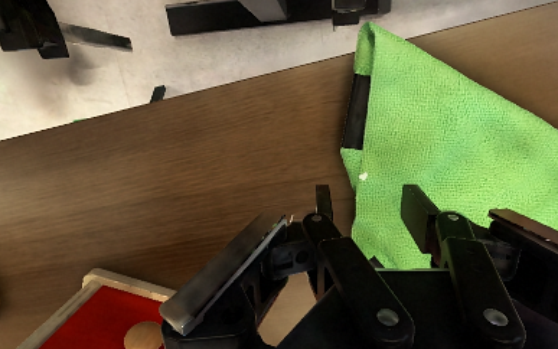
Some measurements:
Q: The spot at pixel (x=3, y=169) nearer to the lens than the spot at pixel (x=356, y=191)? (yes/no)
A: no
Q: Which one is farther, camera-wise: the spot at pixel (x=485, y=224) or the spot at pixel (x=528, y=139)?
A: the spot at pixel (x=485, y=224)
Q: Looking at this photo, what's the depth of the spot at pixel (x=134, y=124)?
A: around 21.1 cm
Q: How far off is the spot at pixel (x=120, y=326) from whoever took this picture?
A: around 22.1 cm
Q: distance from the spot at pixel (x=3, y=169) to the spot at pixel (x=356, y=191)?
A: around 26.2 cm
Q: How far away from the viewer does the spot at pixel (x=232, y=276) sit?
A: around 9.0 cm
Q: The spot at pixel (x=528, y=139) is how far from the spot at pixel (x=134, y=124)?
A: around 26.2 cm
